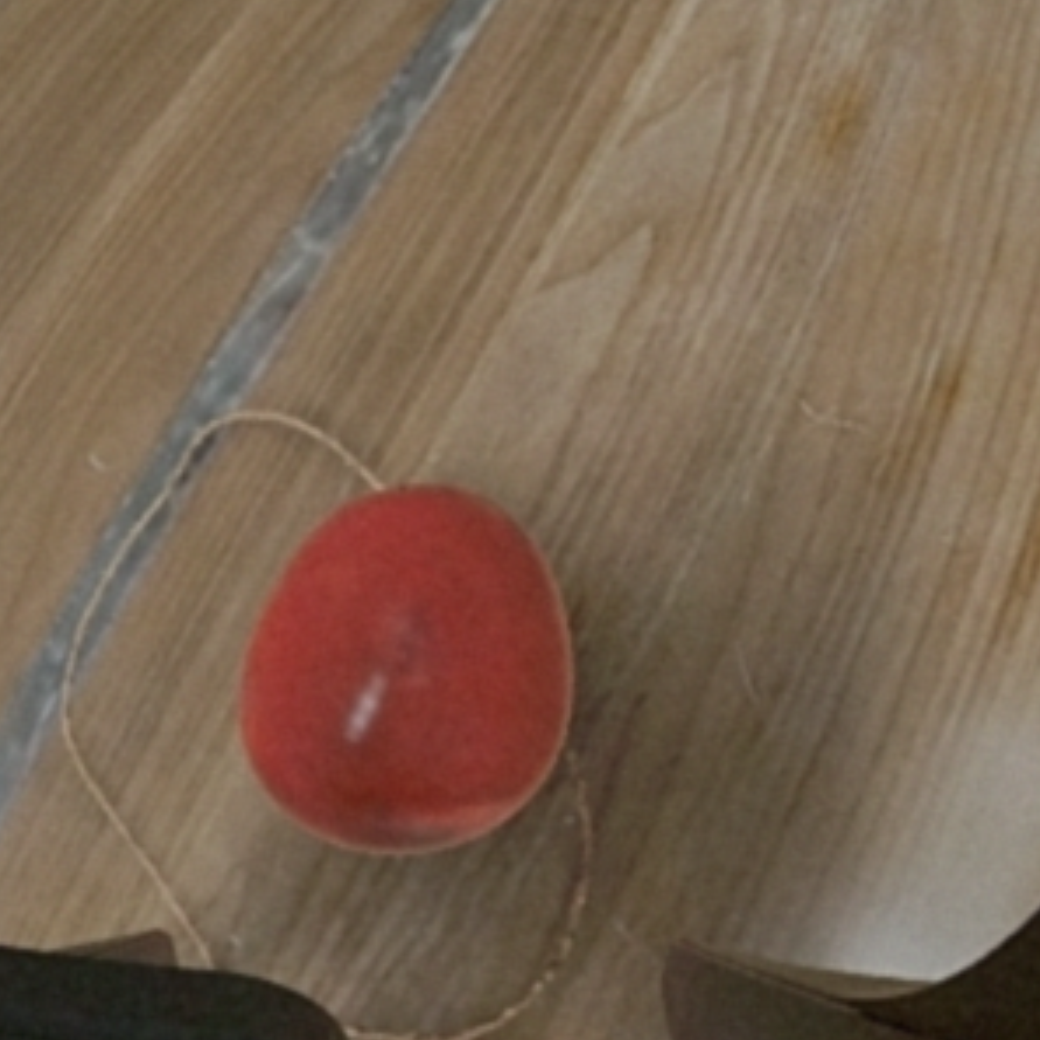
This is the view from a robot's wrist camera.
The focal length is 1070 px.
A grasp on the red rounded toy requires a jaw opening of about 7.1cm.
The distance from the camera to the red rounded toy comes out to 20.3cm.
